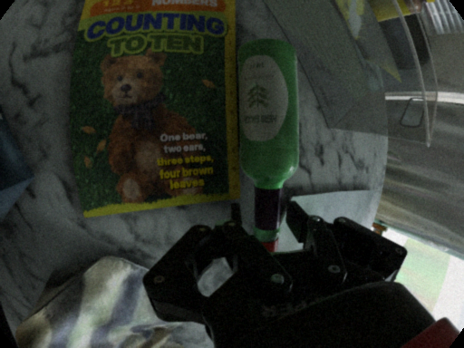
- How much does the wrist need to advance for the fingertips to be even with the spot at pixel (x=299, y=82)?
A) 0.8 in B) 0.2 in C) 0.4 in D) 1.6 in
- D
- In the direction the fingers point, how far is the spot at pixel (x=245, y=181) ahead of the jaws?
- 0.6 in
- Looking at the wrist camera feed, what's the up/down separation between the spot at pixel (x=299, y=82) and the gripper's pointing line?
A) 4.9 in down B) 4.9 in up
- B
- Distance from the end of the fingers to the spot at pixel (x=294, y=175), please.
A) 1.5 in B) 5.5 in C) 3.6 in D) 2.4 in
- D
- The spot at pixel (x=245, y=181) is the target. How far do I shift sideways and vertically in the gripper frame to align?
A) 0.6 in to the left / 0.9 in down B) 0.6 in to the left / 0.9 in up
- B
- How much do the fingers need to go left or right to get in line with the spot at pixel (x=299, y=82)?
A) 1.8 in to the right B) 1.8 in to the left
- A
